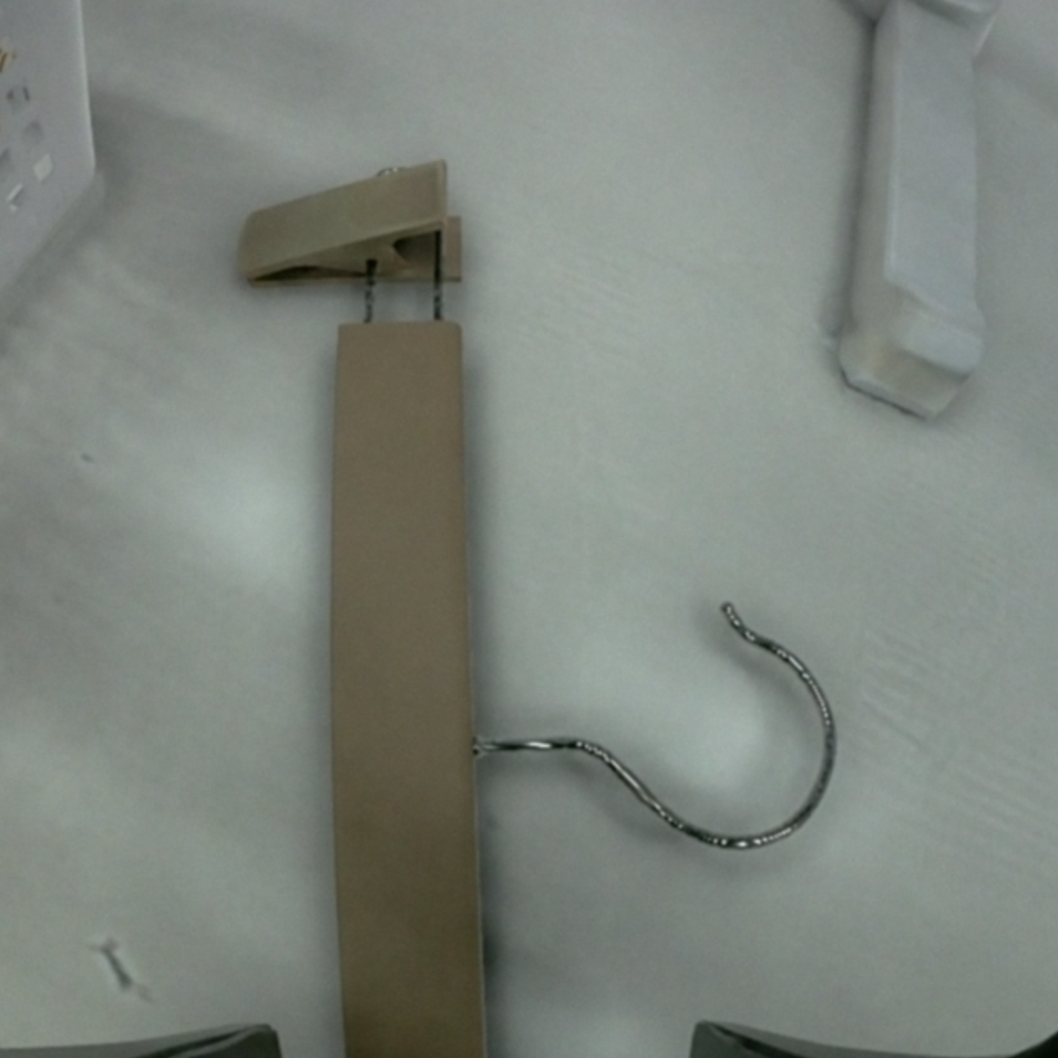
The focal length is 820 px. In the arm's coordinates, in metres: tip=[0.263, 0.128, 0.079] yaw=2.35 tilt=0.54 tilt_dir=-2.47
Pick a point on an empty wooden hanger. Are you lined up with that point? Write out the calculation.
Empty wooden hanger: pixel (405, 988)
Going straight down, the gripper lands at: (474, 974)
Gap right in the image: about -0.014 m
Gap up in the image: about -0.003 m
Image right, in the arm's axes = (cos(yaw), sin(yaw)) = (cos(2.35), sin(2.35)) = (-0.703, 0.711)
Image up, in the arm's axes = (-sin(yaw), cos(yaw)) = (-0.711, -0.703)
Move = gap right * image right + gap up * image up = -0.014 * (-0.703, 0.711) + (-0.003) * (-0.711, -0.703) = (0.012, -0.008) m
Target = tip + move = (0.263, 0.128) + (0.012, -0.008) = (0.275, 0.120) m
Distance to move = sqrt(0.012^2 + (-0.008)^2) = 0.014 m
Lined up (within 0.02 m)? 0.014 < 0.02, so yes
